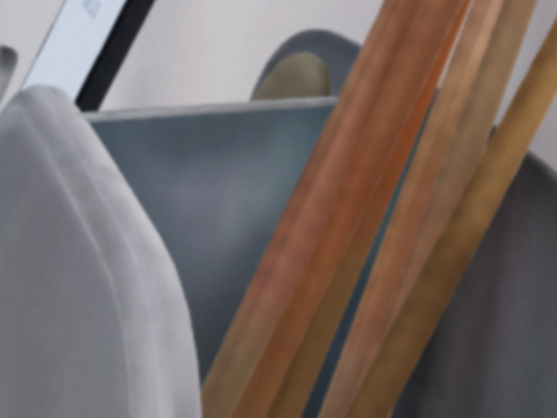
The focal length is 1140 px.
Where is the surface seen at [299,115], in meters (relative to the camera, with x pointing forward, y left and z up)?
(0.198, -0.004, 0.016)

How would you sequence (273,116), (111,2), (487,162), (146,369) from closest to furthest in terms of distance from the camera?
(146,369) → (487,162) → (273,116) → (111,2)

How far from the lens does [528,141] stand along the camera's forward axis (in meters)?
0.17

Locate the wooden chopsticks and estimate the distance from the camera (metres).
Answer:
(266, 311), 0.195 metres

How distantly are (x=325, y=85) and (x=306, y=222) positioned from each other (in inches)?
2.15

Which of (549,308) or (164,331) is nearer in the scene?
(164,331)

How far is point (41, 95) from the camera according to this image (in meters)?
0.19

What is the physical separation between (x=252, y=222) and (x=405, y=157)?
0.097 ft

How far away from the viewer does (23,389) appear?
159mm

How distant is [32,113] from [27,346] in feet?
0.15

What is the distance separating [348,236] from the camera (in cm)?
20.0

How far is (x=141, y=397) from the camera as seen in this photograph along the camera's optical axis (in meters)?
0.13

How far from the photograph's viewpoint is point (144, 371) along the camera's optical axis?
132 millimetres

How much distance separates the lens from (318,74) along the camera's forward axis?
0.24m

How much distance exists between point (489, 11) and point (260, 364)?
7.2cm

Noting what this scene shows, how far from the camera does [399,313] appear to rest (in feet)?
0.58

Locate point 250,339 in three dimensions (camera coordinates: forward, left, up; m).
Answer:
(0.194, 0.005, -0.022)

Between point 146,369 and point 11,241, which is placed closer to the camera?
point 146,369
